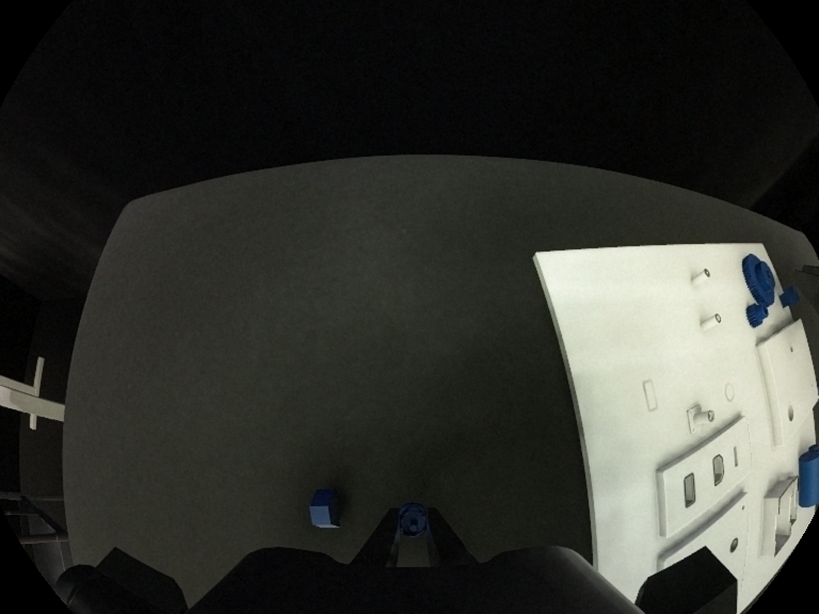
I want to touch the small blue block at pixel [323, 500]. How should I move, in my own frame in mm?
Left 41 millimetres / up 1 millimetre / forward 6 millimetres
